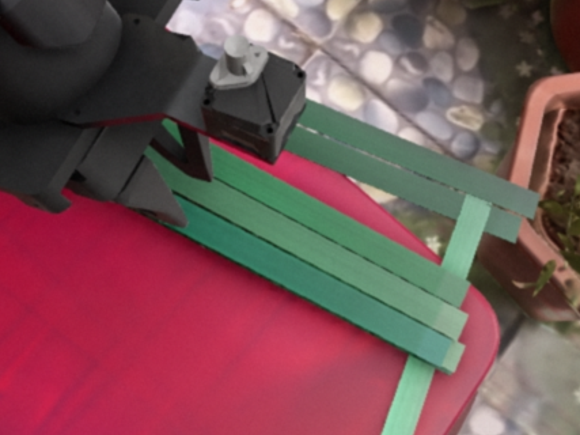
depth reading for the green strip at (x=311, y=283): 42.1 centimeters
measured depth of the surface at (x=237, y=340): 42.1 centimeters
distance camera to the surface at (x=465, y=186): 45.8 centimeters
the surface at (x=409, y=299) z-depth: 42.5 centimeters
